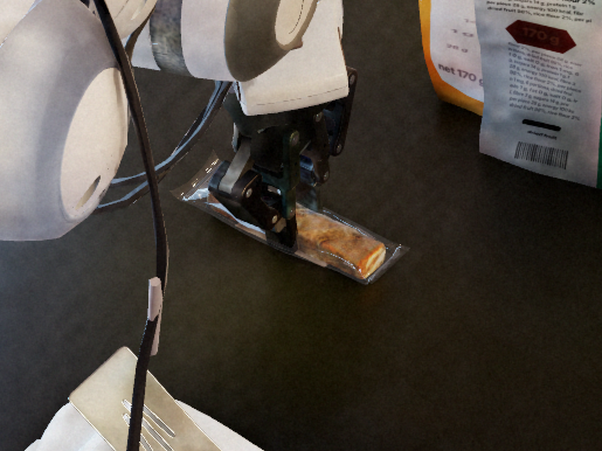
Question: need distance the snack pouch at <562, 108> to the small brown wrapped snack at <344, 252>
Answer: Estimated: 0.5 feet.

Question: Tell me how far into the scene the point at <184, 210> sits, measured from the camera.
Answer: Its depth is about 6.8 feet.

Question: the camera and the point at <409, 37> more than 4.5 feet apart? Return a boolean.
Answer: true

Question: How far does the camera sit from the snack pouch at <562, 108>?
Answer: Roughly 6.7 feet from the viewpoint.

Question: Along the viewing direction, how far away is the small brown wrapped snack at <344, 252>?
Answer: Around 6.6 feet.

